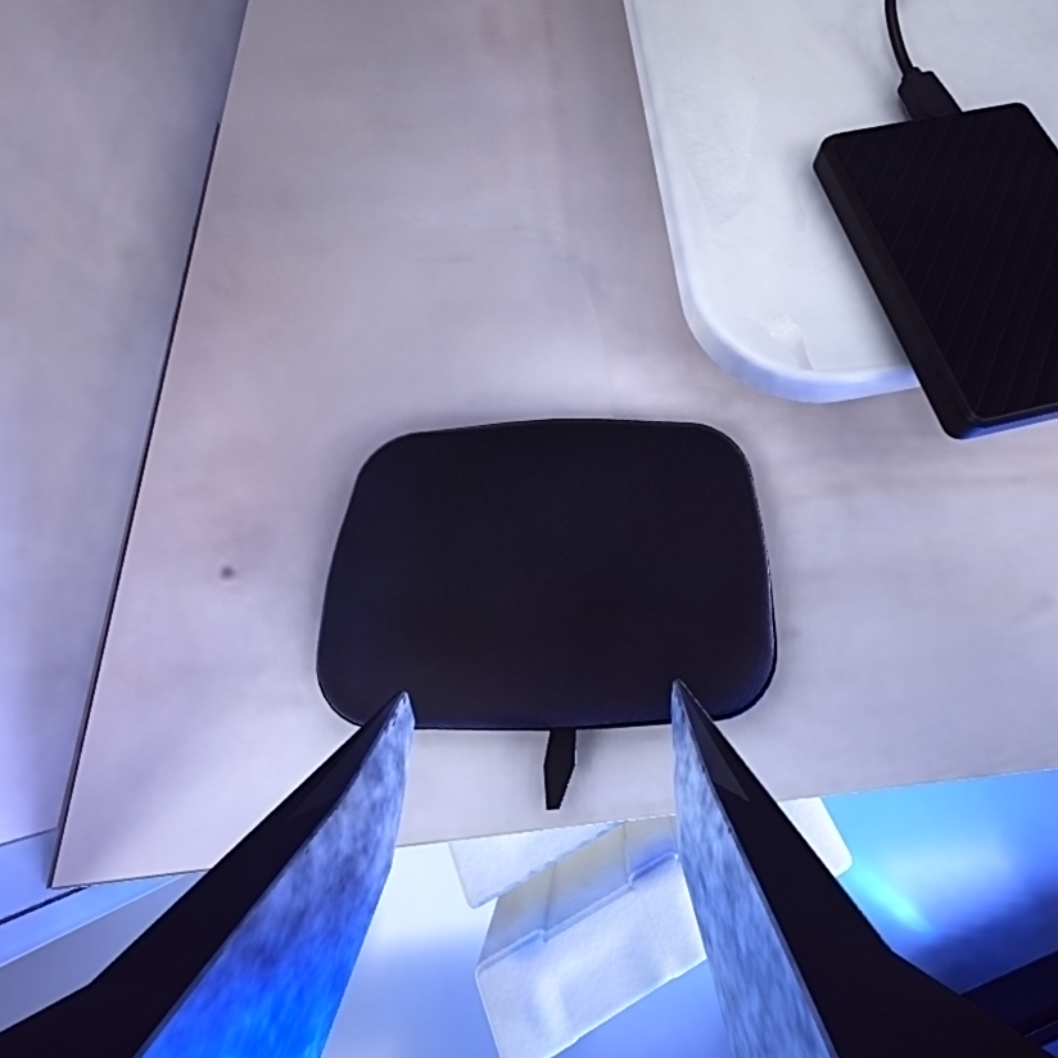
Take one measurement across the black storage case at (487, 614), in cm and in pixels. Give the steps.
True size: about 14.4 cm
Edge pixels: (321, 614), (773, 614)
Size in the image = 773 - 321 = 452 px
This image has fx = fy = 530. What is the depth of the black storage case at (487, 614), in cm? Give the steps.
Depth = focal length * true size / size in the image = 530 * 14.4 / 452 = 16.9 cm
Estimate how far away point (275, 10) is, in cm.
32.1
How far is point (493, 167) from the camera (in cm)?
27.9
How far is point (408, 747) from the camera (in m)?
0.101
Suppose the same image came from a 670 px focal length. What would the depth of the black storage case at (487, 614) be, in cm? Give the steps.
Depth = focal length * true size / size in the image = 670 * 14.4 / 452 = 21.3 cm
